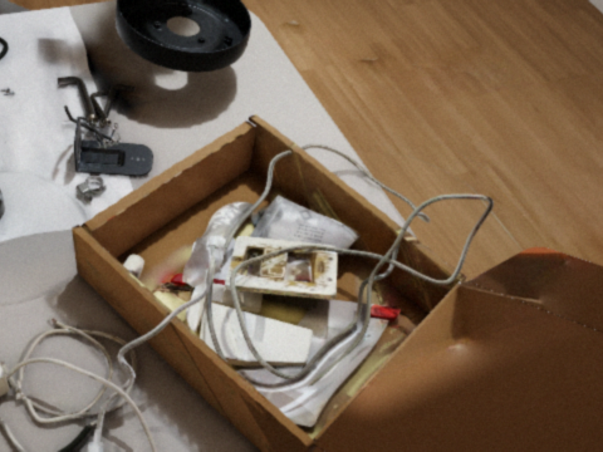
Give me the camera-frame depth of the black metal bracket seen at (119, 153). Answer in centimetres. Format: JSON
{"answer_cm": 75.5}

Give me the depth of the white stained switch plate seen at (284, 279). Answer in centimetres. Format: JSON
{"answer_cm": 66.3}

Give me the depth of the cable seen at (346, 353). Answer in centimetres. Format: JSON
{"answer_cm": 64.8}

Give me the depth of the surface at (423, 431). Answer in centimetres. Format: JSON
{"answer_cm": 52.4}

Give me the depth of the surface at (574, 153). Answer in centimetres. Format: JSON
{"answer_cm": 205.7}

